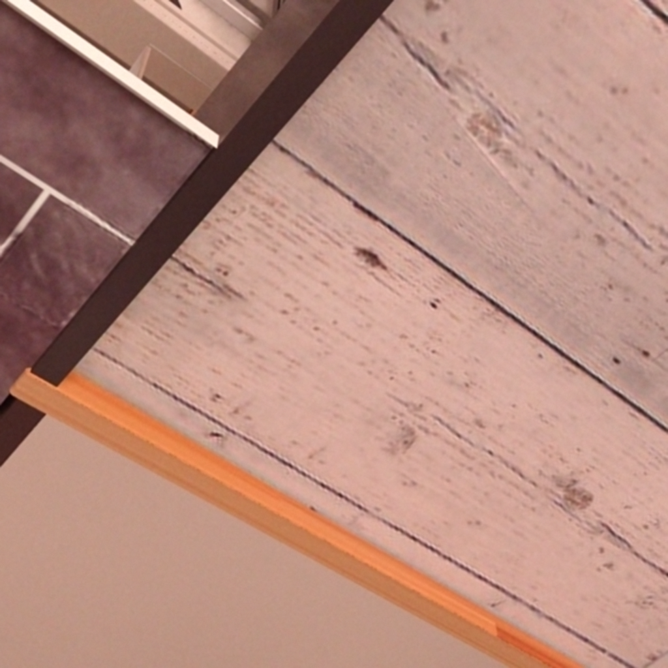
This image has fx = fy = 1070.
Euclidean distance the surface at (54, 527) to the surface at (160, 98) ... 18.9 cm
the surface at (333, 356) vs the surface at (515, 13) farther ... the surface at (333, 356)
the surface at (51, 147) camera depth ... 33.1 cm
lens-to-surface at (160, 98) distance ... 32.4 cm
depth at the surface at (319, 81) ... 31.8 cm
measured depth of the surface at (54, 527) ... 42.5 cm
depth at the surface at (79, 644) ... 46.8 cm
